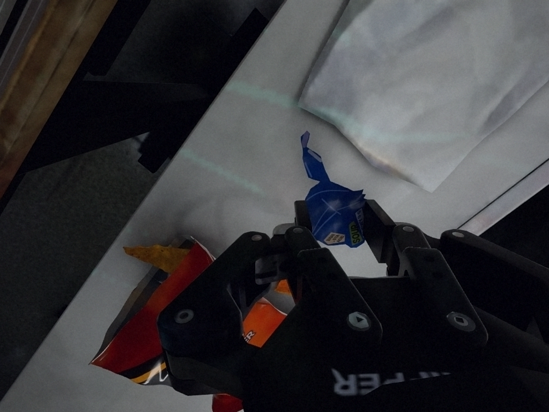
Depth to the blue wrapper near x=332, y=220, please. A rough figure will do. Tell me briefly. It's roughly 17 centimetres from the lens.
Estimate the camera's range to pixel x=306, y=240. A rough figure will do. Tell me briefly. 11 centimetres from the camera.
For my depth test, please say which of pixel x=304, y=281 and pixel x=513, y=133 is the farther object. Tell me briefly. Looks like pixel x=513, y=133.
